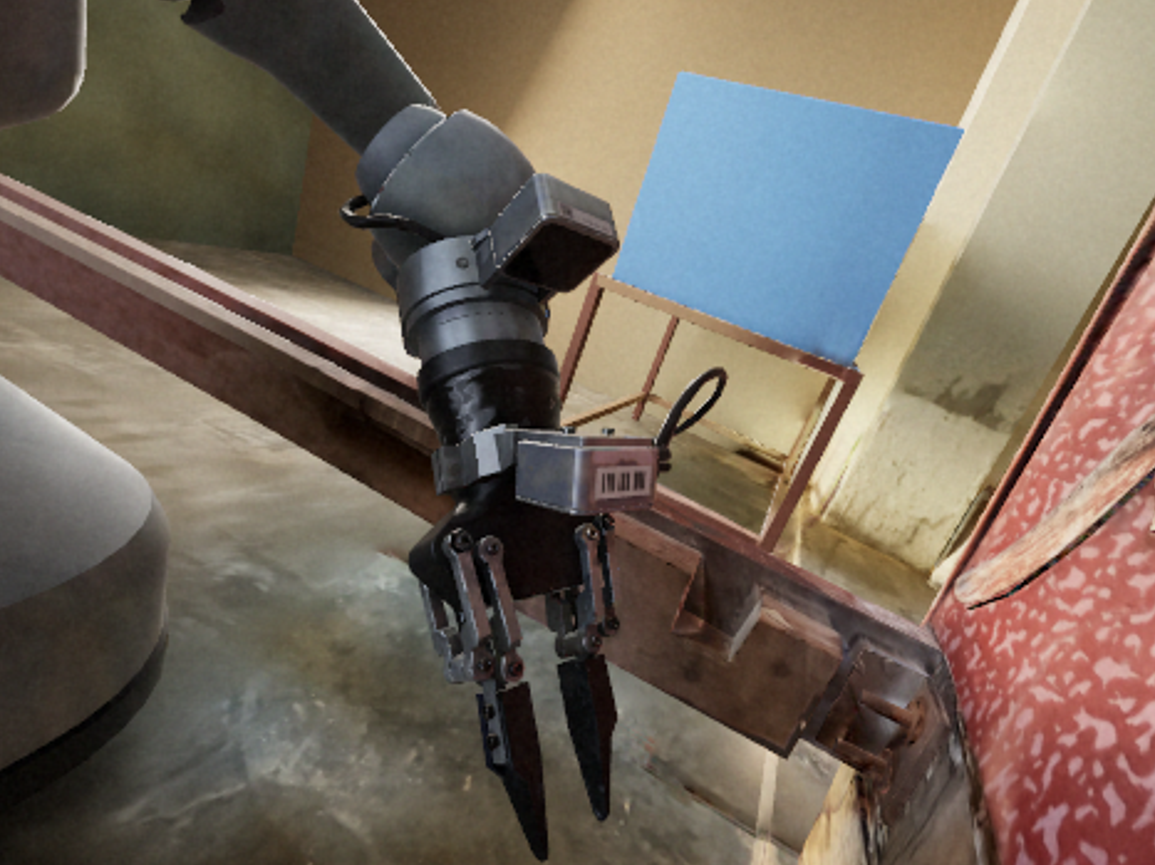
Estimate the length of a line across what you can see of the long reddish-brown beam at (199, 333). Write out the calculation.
Real size ≈ 10.9 cm
Edge pixels: (176, 375), (228, 285)
Size in pixels = √((228 - 176)² + (375 - 285)²) = 104 px
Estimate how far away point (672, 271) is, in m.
1.212
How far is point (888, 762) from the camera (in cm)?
32.4
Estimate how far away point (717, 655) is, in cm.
35.1
